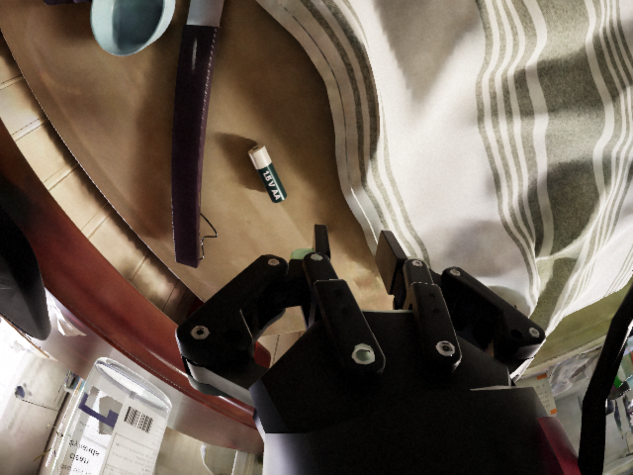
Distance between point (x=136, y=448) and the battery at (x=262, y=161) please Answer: Straight line: 23.6 cm.
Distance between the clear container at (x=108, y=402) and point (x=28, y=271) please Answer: Straight line: 11.7 cm.
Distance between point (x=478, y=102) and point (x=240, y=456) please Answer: Straight line: 58.1 cm.
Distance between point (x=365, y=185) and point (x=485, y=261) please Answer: Straight line: 14.3 cm.
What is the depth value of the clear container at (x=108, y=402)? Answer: About 13.5 cm.
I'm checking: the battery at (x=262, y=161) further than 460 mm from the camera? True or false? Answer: false
